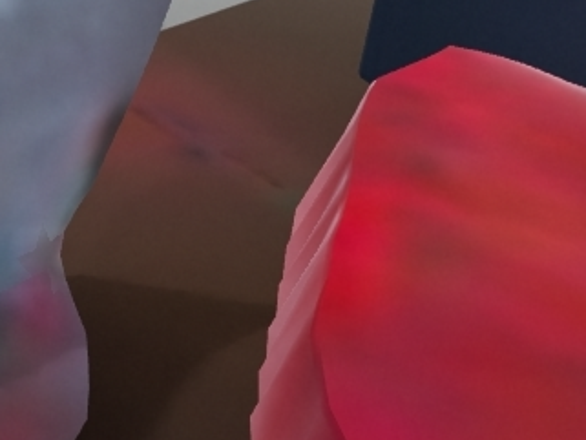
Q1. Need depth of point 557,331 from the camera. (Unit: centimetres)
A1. approximately 14.8 cm

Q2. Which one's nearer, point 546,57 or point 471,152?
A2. point 471,152

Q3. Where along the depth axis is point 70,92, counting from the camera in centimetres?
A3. approximately 19.2 cm

